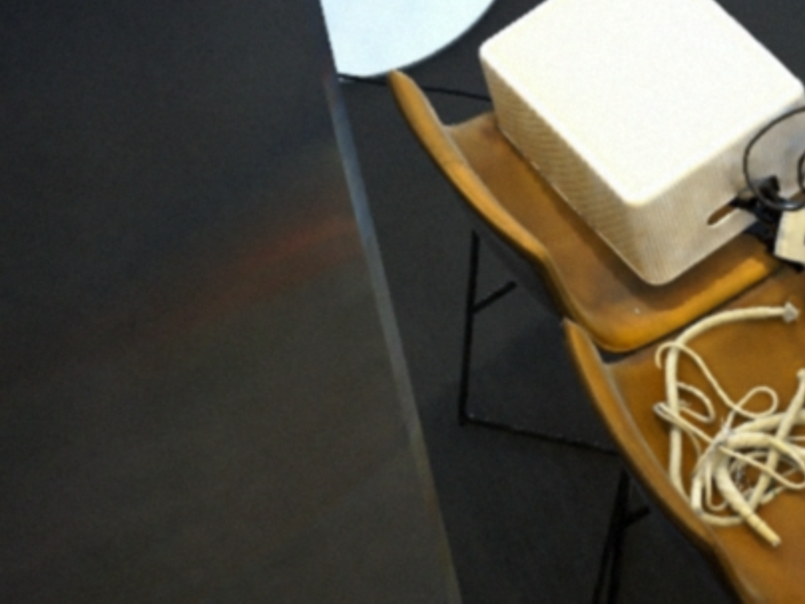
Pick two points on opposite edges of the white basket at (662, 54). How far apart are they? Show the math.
Physical size ≈ 31.7 cm
Edges: (559, 193), (733, 19)
Size in the image = sqrt((733 - 559)^2 + (193 - 19)^2) = 246 px
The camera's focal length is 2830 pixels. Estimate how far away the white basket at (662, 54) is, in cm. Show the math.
Depth = focal length * physical size / size in the image = 2830 * 31.7 / 246 = 364.7 cm
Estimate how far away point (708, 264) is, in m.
3.634
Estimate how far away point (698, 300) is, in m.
3.602
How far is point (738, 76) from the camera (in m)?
3.531
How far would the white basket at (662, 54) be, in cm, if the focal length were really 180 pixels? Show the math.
Depth = focal length * physical size / size in the image = 180 * 31.7 / 246 = 23.2 cm
